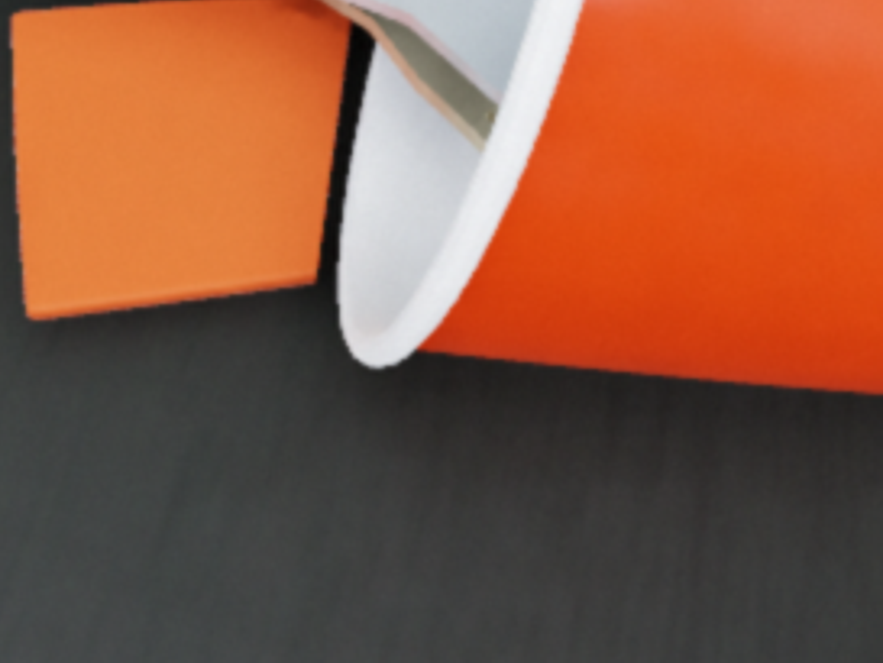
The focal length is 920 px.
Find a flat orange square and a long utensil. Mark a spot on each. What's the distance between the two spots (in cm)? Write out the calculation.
Flat orange square: at (234, 114), depth ≈ 12.0 cm
Long utensil: at (490, 8), depth ≈ 10.9 cm
Gap in the image plane ≈ 3.5 cm
Depth gap = 12.0 − 10.9 = 1.1 cm
Distance = √(gap in the image plane² + depth gap²) = √(3.5² + 1.1²) = 3.7 cm
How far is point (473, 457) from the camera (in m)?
0.10
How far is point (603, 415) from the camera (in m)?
0.11
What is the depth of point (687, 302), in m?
0.07
